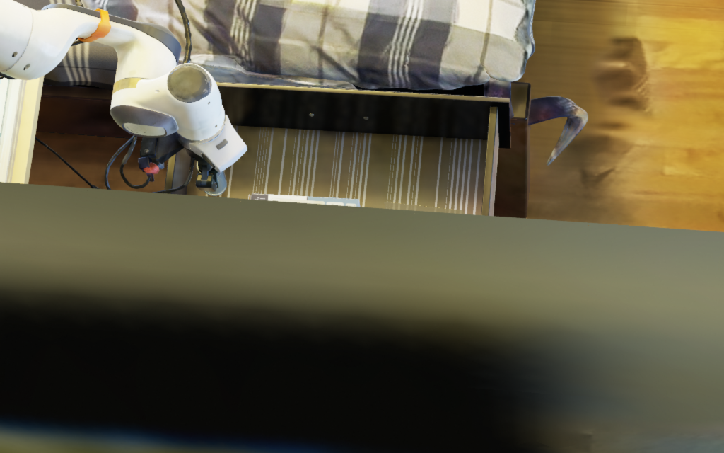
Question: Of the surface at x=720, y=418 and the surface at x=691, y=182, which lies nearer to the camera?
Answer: surface at x=720, y=418

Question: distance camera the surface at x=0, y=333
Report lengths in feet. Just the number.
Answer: 11.3

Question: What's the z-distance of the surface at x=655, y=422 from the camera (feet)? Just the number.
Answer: 11.5

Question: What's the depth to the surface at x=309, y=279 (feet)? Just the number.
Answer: 10.3

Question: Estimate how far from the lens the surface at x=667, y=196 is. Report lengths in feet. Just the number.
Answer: 18.1

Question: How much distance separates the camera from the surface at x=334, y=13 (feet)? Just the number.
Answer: 16.6

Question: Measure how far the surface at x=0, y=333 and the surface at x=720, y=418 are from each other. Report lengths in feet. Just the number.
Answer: 3.2

